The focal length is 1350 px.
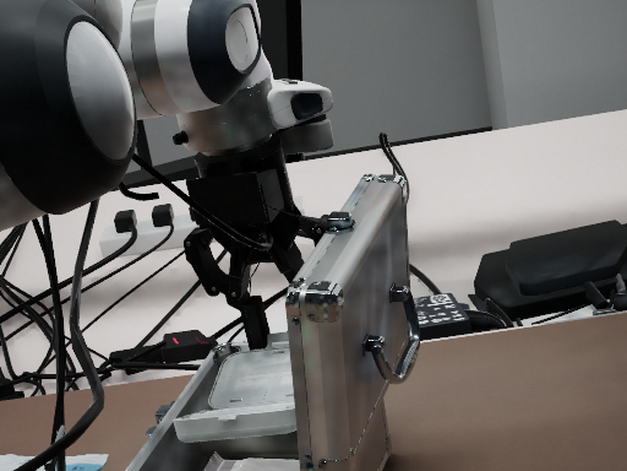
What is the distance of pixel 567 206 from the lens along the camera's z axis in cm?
183.5

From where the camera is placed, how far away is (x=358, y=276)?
40.24 inches

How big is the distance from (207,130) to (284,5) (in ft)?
4.683

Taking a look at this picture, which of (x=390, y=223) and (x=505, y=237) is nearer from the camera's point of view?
(x=390, y=223)

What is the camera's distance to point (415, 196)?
77.65 inches

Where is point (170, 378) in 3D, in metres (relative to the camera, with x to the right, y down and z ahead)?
(-0.160, 0.160, 1.508)

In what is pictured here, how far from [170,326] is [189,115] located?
0.609 m

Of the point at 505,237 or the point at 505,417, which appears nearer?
the point at 505,417

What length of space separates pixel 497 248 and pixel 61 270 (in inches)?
24.86

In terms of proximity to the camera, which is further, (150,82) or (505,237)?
(505,237)

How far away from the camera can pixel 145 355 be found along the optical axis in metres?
1.572

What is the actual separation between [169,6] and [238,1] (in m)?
0.059

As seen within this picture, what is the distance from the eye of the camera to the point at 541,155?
6.724ft

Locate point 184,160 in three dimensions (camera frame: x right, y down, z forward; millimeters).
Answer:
(-237, -138, 2473)

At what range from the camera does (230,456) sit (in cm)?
120.8

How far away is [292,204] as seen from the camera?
46.09 inches

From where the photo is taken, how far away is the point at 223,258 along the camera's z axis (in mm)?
1873
